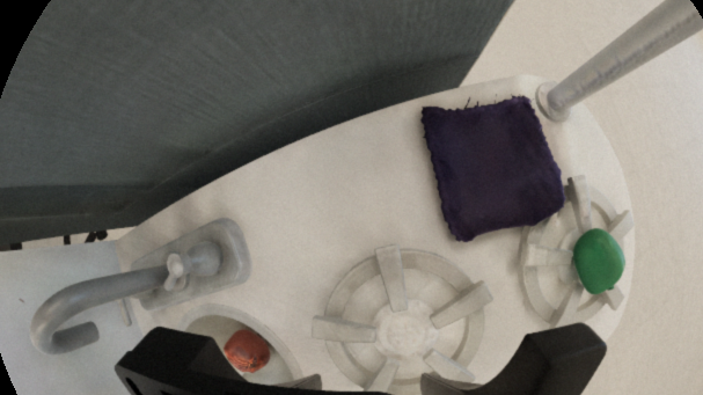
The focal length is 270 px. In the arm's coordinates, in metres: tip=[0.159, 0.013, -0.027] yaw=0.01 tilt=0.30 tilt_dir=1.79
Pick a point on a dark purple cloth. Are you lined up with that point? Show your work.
Dark purple cloth: at (476, 176)
Going straight down, the gripper lands at: (375, 340)
Error right in the picture: about 0.078 m
Error up in the picture: about 0.127 m
Picture right, in the arm's axes = (cos(yaw), sin(yaw)) = (cos(0.01), sin(0.01)) = (1.000, 0.010)
Picture up, in the arm's axes = (-sin(yaw), cos(yaw)) = (-0.010, 1.000)
Move = error right * picture right + error up * picture up = 0.078 * (1.000, 0.010) + 0.127 * (-0.010, 1.000) = (0.077, 0.128) m
Goal = tip + move = (0.159, 0.013) + (0.077, 0.128) = (0.236, 0.141) m
Length of the move = sqrt(0.077^2 + 0.128^2) = 0.149 m
Lined up (within 0.02 m)? 0.149 >= 0.02, so no
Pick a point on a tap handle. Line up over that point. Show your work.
Tap handle: at (197, 263)
Going straight down, the gripper lands at: (375, 340)
Error right in the picture: about -0.129 m
Error up in the picture: about 0.064 m
Picture right, in the arm's axes = (cos(yaw), sin(yaw)) = (cos(0.01), sin(0.01)) = (1.000, 0.010)
Picture up, in the arm's axes = (-sin(yaw), cos(yaw)) = (-0.010, 1.000)
Move = error right * picture right + error up * picture up = -0.129 * (1.000, 0.010) + 0.064 * (-0.010, 1.000) = (-0.130, 0.063) m
Goal = tip + move = (0.159, 0.013) + (-0.130, 0.063) = (0.029, 0.076) m
Length of the move = sqrt((-0.130)^2 + 0.063^2) = 0.144 m
Lined up to begin with (within 0.02 m)? 0.144 >= 0.02, so no
